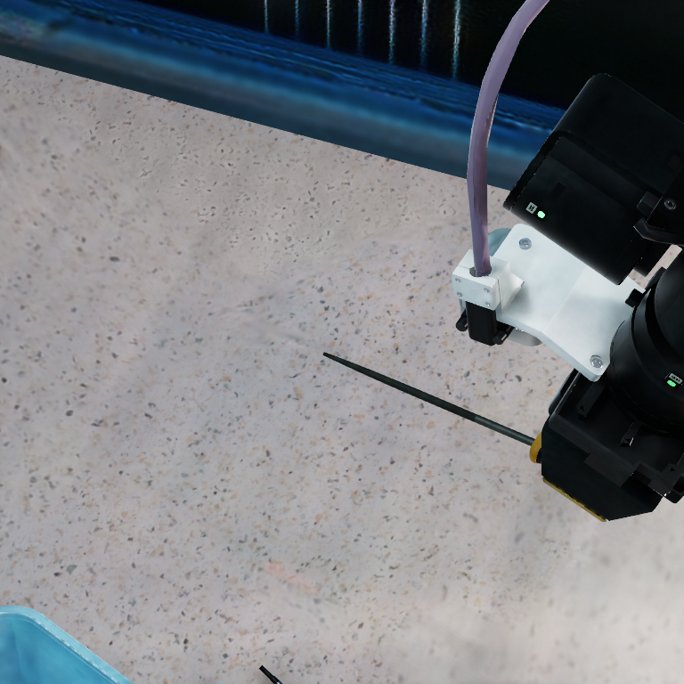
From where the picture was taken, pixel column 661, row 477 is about 1.09 m away.
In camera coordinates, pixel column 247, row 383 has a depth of 1.30 m.
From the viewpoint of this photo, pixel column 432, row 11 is 1.40 m away.
